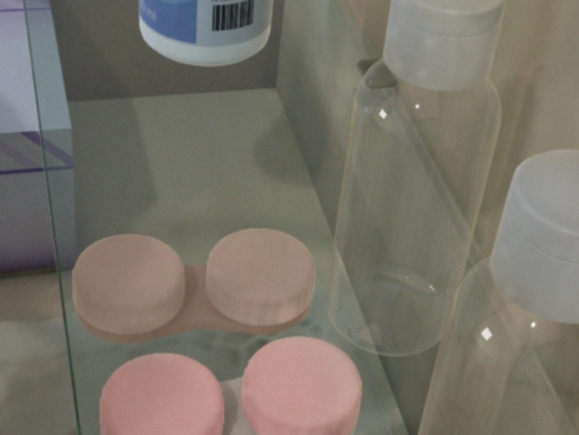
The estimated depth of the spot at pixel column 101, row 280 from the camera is ten inches.
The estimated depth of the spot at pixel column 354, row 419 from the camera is nine inches.
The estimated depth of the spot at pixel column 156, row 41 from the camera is fourteen inches.
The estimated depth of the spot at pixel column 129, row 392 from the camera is nine inches.
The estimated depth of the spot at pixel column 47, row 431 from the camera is fourteen inches.
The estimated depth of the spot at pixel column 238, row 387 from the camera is ten inches.
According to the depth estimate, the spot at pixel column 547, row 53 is ten inches from the camera.
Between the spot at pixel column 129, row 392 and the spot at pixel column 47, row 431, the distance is five inches.
